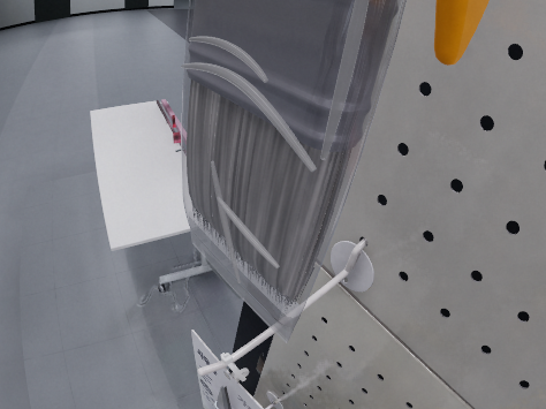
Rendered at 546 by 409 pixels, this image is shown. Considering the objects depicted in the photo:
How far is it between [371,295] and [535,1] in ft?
0.540

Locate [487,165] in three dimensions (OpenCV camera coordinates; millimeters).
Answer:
(81, -14, 103)

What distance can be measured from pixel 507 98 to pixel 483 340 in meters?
0.108

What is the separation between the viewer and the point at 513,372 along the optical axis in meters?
0.110

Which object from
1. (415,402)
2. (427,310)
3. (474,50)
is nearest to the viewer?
(474,50)

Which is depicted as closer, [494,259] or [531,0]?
[531,0]

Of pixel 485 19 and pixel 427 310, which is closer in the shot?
pixel 485 19

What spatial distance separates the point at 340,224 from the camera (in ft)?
0.594

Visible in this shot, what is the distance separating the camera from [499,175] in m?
0.100

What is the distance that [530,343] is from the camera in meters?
0.101

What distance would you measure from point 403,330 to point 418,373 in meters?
0.033

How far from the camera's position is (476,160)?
10.7 cm

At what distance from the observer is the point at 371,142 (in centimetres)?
14.6

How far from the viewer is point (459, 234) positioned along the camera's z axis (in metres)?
0.122

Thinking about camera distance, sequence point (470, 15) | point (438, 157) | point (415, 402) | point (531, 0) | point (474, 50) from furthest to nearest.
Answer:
point (415, 402)
point (438, 157)
point (474, 50)
point (531, 0)
point (470, 15)

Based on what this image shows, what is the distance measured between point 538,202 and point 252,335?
0.467 meters

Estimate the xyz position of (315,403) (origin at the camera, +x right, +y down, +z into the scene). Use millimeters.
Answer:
(40, 197, 278)

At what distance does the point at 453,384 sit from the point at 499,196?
11.1cm

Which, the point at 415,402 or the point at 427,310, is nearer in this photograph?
the point at 427,310

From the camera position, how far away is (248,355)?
52.7 centimetres

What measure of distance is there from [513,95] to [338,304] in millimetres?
162

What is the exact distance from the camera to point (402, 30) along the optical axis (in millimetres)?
113

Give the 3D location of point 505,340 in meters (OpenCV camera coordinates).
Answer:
(0.104, 0.063, 0.112)
